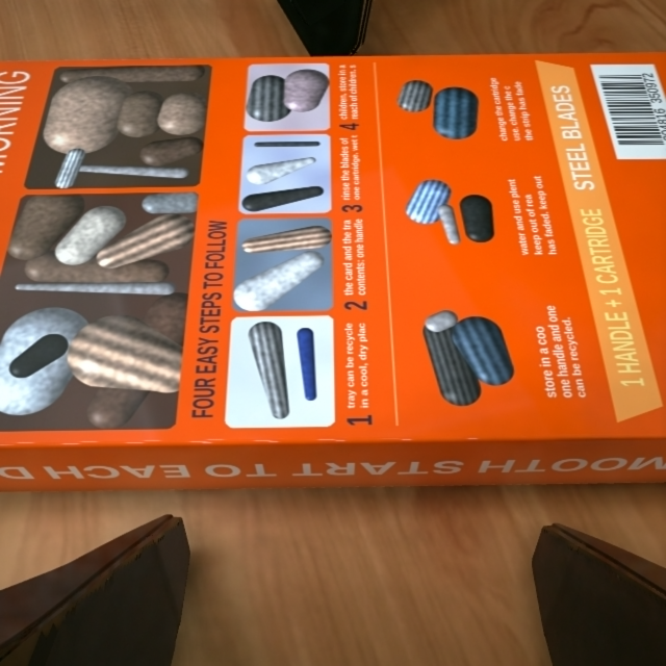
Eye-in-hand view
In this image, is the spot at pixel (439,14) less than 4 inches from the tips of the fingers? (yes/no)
no
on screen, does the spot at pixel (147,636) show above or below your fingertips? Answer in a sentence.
The spot at pixel (147,636) appears below the fingertips in the photo.
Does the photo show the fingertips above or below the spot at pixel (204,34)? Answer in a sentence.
In the photo, the fingertips are below the spot at pixel (204,34).
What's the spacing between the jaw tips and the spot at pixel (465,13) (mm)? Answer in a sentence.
Measured at the fingertips, my distance to the spot at pixel (465,13) is 167 millimeters.
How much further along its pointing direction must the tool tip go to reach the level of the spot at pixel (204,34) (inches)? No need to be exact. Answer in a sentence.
Along where the gripper points, the separation between its tips and the spot at pixel (204,34) is 6 inches.
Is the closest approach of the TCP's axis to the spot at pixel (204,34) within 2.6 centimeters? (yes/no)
no
